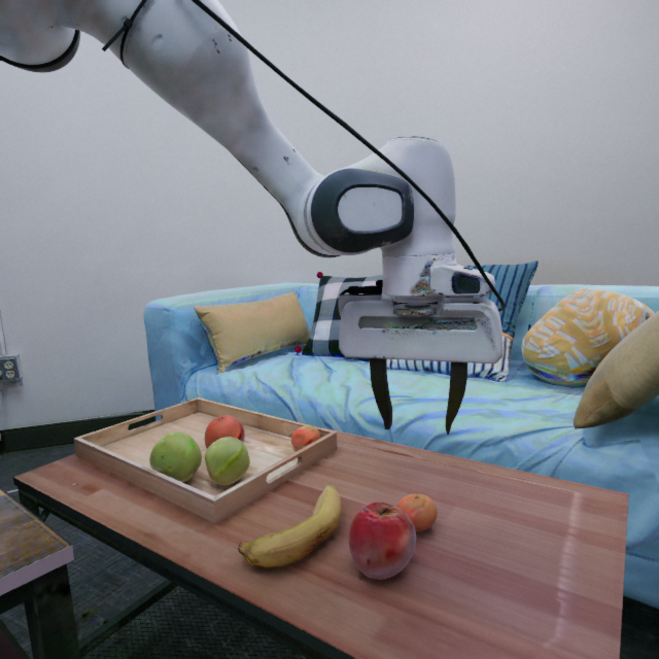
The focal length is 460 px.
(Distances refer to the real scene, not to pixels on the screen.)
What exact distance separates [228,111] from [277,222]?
6.255 feet

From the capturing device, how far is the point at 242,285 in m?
2.356

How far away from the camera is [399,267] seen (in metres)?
0.529

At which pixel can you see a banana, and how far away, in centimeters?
(300, 540), 54.7 centimeters

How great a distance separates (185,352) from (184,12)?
126.3cm

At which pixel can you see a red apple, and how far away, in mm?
[376,556], 498 mm

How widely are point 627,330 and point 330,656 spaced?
1.048 m

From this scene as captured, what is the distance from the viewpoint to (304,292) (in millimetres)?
2049

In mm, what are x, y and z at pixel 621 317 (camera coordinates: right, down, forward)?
(722, -29, 1137)

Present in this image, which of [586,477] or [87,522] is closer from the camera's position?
[87,522]

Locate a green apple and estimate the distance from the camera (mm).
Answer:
[178,465], 726 mm

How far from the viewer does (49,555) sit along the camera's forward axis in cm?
43.2

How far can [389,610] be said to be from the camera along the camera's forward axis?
477 millimetres

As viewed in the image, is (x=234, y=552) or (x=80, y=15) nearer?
(x=80, y=15)

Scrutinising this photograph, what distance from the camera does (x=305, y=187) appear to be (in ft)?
1.927

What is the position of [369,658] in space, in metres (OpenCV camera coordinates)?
(0.036, 0.301, 0.421)

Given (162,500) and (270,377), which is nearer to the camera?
(162,500)

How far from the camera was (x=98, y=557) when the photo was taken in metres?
1.343

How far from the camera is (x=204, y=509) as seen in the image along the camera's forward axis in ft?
2.139

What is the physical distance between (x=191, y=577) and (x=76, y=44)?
621 mm
